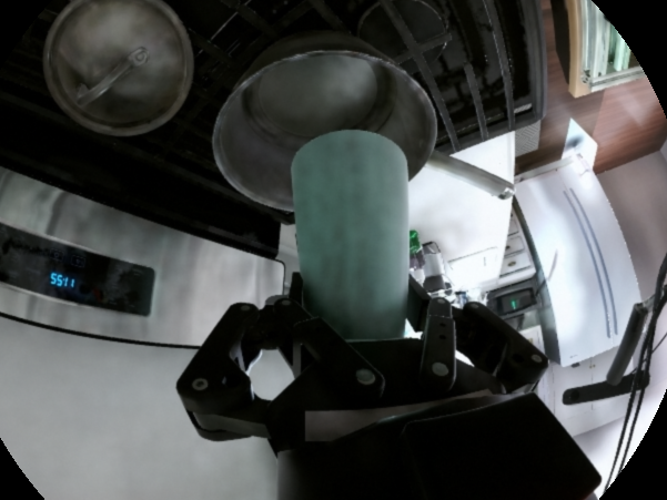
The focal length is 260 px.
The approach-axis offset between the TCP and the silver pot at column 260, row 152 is 14.5 cm.
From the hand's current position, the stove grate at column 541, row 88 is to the right.
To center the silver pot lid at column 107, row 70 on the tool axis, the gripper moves 22.9 cm left and 20.0 cm up.
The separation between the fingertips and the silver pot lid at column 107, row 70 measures 30.8 cm.
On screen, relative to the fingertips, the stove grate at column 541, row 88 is higher.
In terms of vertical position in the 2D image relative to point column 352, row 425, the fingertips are further up.
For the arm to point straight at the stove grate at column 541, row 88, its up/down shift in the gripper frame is 22.1 cm up.
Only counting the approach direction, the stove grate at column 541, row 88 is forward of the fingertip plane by 9.5 cm.
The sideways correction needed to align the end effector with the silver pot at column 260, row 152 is 8.4 cm left.
